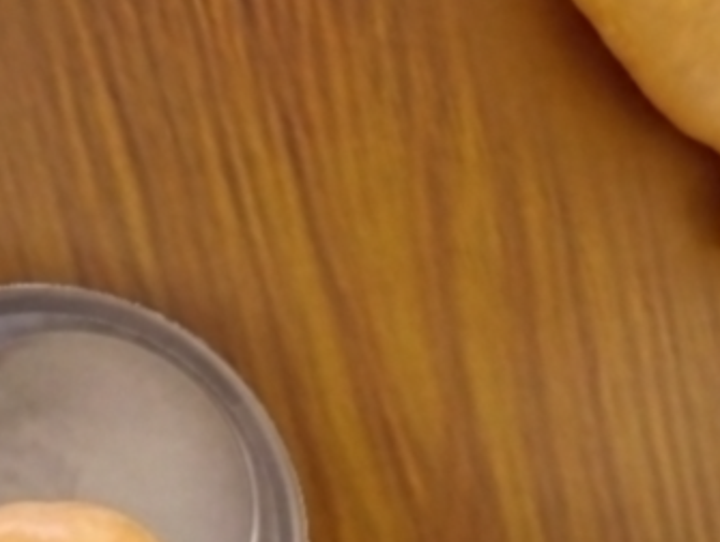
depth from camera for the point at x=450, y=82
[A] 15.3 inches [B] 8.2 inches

[B] 8.2 inches

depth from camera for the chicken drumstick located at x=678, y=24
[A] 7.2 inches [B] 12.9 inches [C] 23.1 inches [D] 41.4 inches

[A] 7.2 inches

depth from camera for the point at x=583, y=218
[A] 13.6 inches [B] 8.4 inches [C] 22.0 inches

[B] 8.4 inches

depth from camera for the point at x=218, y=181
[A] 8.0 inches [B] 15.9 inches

[A] 8.0 inches

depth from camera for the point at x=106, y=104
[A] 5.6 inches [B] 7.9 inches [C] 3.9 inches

[B] 7.9 inches

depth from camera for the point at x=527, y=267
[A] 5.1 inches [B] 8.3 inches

[B] 8.3 inches

